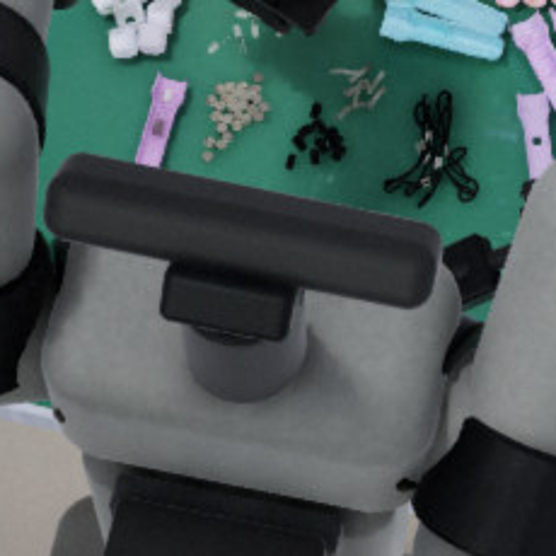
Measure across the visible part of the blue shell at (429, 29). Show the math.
Physical size ≈ 8.8 cm
Edges: (384, 18), (502, 48)
Size in pixels = √((502 - 384)² + (48 - 18)²) = 122 px
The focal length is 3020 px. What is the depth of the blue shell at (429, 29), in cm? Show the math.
Depth = focal length · physical size / size in pixels = 3020 · 8.8 / 122 = 217.8 cm
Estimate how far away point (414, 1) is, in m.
2.202
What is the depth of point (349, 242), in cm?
135.6
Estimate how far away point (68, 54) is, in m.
2.162
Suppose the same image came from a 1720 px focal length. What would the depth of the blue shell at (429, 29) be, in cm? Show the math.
Depth = focal length · physical size / size in pixels = 1720 · 8.8 / 122 = 124.1 cm
